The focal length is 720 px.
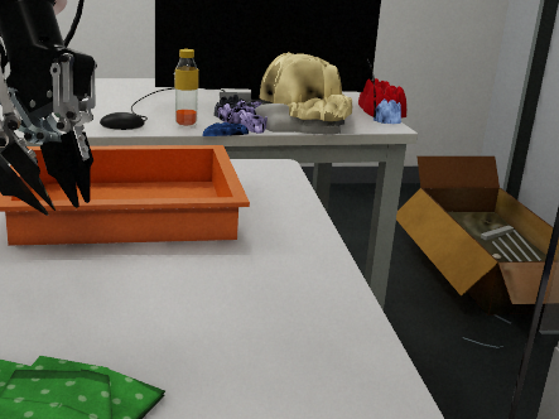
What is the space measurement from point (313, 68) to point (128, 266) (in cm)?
83.2

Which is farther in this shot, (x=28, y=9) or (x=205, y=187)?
(x=205, y=187)

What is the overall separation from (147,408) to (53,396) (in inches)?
3.67

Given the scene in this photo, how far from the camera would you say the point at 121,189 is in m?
1.284

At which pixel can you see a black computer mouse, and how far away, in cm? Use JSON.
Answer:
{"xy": [126, 118], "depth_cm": 158.2}

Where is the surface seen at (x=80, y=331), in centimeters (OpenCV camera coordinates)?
(-24.0, 14.7, 84.9)

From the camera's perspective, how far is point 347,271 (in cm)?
104.9

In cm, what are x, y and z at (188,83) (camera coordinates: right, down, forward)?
(-20.3, -28.0, 159.3)

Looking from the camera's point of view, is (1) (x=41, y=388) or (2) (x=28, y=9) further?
(1) (x=41, y=388)

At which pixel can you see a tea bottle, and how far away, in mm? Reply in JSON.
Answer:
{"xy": [188, 66], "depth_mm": 1585}

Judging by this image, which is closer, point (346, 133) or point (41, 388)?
point (41, 388)

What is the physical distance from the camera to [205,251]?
107.8 cm

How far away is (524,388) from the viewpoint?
211.8 centimetres

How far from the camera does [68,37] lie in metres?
0.657

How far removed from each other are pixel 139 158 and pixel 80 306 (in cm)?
45.9

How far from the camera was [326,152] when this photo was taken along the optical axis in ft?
5.529

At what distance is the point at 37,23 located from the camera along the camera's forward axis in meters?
0.588

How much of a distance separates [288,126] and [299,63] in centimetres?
15.3

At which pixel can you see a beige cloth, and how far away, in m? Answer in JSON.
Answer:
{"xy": [300, 83], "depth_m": 1.673}

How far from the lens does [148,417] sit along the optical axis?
2.338 feet
